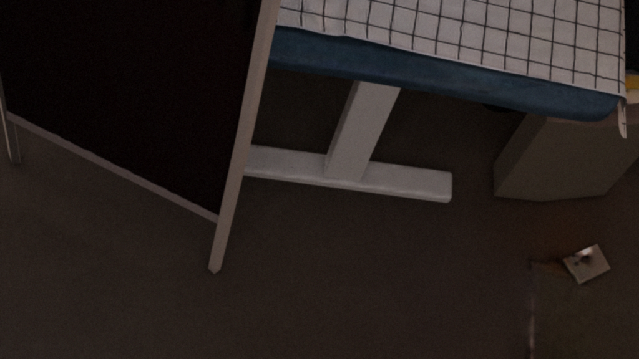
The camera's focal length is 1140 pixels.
### Any idea how far the spot at pixel (604,157) is from the spot at pixel (397,31), in cm? Return JSON.
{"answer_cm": 78}

### What's the camera depth reading for the spot at pixel (632,40), in cm? Return JSON.
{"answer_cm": 222}

### Could you estimate how far the spot at pixel (185,199) is from the camera, in cm? Return JSON.
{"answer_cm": 215}

### Depth check: is the spot at pixel (205,144) in front of the spot at pixel (604,157) from the camera's point of view? Return JSON.
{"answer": true}

### Tell me the distance from the viewpoint to the spot at pixel (422,80). (in cm) Return JSON.
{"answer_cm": 178}

### i need the depth for the spot at pixel (397,31)
(in cm) Return JSON.
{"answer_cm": 182}

### Distance of the spot at pixel (244,131) from the lens, in cm? Return JSON.
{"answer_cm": 182}

### Let me check the distance from the spot at pixel (632,40) to the spot at pixel (205,144). (in cm) Return JSON.
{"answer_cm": 88}

